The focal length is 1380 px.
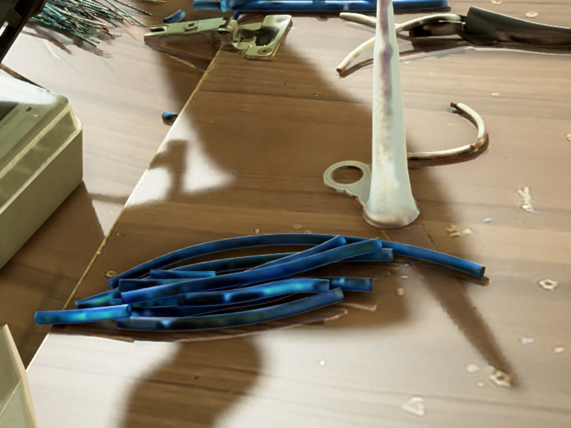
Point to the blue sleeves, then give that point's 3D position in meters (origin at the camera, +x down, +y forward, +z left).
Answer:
(326, 6), at (-0.115, 0.768, -0.023)

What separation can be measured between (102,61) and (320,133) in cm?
14.8

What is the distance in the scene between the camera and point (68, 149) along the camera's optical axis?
647 mm

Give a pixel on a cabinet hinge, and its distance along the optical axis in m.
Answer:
[215,35], 0.755 m

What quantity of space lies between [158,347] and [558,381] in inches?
6.35

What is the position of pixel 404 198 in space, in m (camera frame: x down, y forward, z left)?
(-0.007, 0.607, -0.052)

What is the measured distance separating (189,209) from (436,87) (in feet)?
0.48

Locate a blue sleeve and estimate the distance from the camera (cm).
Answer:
(310, 303), 56.9 cm

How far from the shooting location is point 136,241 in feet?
2.05

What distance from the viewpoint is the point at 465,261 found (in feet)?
1.89

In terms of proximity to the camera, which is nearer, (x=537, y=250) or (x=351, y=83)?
(x=537, y=250)

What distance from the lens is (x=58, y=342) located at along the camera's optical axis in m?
0.58

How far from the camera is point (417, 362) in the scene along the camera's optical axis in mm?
541

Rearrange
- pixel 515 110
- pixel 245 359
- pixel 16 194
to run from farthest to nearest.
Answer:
pixel 515 110 → pixel 16 194 → pixel 245 359

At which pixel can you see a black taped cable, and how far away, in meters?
[507, 28], 0.720 meters

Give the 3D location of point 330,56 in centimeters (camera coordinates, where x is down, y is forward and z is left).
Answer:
(-8.4, 73.4, -2.4)

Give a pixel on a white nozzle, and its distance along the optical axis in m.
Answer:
[395, 200], 0.605 m

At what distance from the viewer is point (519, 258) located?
1.915ft

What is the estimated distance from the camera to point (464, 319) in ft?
1.83

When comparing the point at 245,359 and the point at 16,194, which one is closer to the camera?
the point at 245,359

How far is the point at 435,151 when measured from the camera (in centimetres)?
65.2

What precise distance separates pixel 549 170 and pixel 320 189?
104mm
